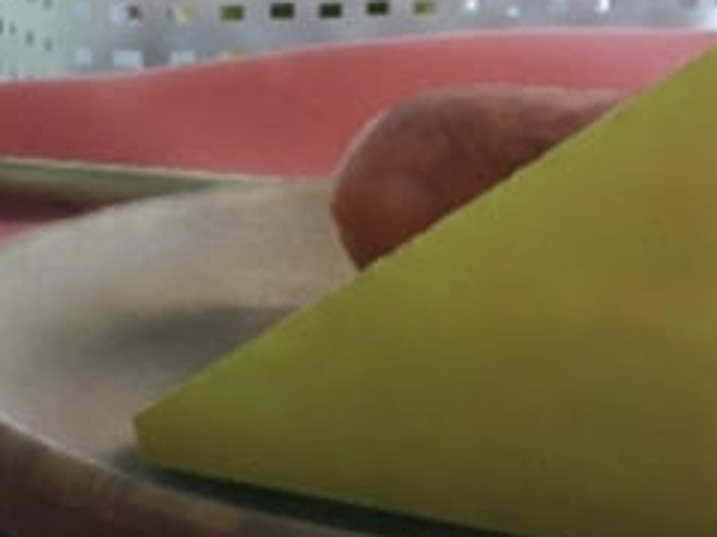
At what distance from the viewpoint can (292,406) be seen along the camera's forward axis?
212 millimetres

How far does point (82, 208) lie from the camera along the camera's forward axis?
0.355 m

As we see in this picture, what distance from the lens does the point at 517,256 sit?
0.662 feet

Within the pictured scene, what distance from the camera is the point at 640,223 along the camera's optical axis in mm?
197

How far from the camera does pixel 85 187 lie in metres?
0.354

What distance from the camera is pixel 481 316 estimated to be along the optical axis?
0.668ft

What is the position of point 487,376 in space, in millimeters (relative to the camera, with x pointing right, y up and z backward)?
(10, -9, -204)

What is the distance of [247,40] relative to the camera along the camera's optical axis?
1.406 ft

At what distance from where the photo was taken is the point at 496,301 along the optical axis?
0.666 feet
